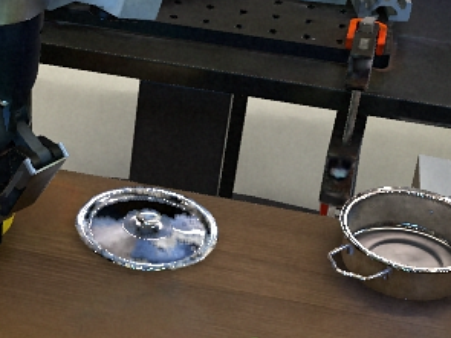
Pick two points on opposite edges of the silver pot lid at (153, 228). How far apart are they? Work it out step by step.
Real span ≈ 9.9 cm
Opposite edges: (76, 228), (218, 228)
Apparent span = 218 − 76 = 142 px
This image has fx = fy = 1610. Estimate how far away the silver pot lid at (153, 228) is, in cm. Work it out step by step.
Depth = focal length × real span ÷ apparent span = 1610 × 9.9 ÷ 142 = 112.2 cm
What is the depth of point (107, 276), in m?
1.072
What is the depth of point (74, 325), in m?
1.028
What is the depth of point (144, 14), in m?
1.002
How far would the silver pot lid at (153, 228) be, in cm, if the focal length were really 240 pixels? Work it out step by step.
Depth = focal length × real span ÷ apparent span = 240 × 9.9 ÷ 142 = 16.7 cm
